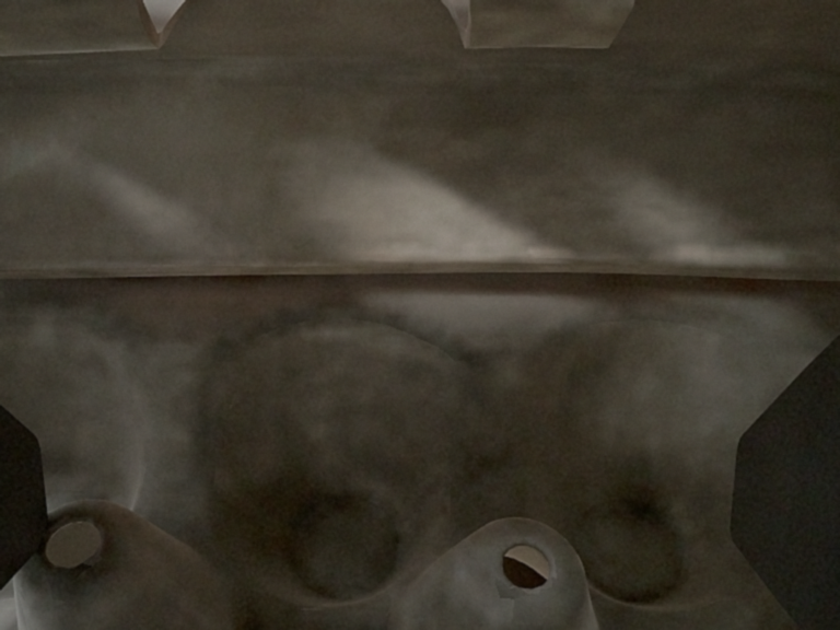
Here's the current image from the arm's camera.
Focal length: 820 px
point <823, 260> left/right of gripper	right
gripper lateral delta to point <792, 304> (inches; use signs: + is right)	2.5
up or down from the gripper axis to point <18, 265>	up
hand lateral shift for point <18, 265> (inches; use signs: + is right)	-2.3
